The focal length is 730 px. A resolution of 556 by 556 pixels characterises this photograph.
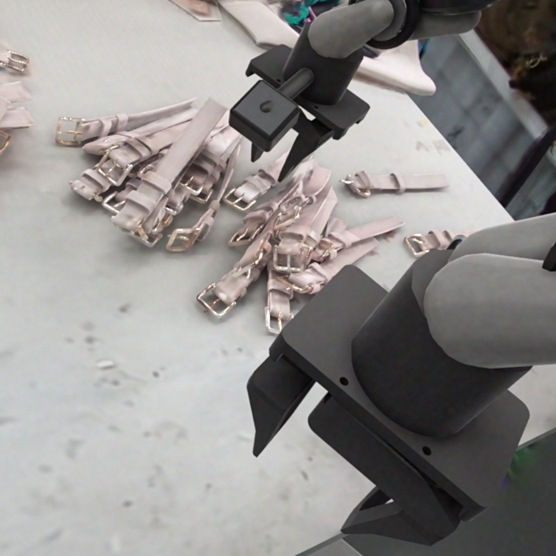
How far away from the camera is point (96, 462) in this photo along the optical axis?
47.0 centimetres

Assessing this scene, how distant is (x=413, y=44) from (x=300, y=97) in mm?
481

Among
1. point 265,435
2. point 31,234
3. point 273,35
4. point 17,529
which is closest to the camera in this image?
point 265,435

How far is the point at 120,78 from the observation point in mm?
749

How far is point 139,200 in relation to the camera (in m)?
0.57

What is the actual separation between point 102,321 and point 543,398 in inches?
16.61

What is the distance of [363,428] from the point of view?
0.28m

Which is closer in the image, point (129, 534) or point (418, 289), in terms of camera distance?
point (418, 289)

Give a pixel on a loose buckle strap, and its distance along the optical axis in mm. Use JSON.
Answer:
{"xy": [272, 173], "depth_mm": 732}

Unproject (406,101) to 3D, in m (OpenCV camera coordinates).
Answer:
(0.172, -0.236, 0.979)

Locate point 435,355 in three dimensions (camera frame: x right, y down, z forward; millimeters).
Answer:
(54, 27, 249)

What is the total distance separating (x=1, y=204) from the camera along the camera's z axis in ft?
1.89

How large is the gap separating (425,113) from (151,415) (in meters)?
1.45

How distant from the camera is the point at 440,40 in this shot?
1.73 meters

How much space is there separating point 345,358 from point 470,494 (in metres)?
0.07

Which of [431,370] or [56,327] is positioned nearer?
[431,370]

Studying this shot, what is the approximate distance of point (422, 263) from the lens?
268mm

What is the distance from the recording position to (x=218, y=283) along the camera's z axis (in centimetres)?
59.6
